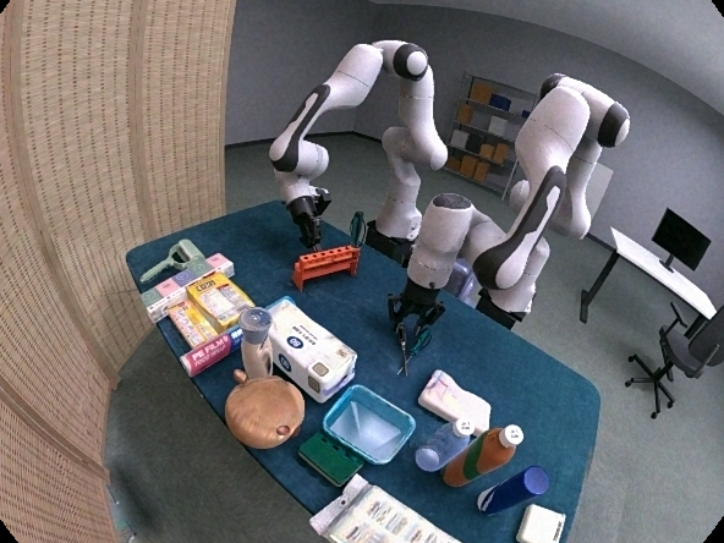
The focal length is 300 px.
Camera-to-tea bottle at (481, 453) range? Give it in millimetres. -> 358mm
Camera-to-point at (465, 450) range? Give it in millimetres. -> 405mm
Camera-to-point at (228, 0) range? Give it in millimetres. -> 891mm
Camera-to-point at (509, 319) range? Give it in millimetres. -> 870mm
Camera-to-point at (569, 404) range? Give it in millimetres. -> 610mm
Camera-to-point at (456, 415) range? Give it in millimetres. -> 538mm
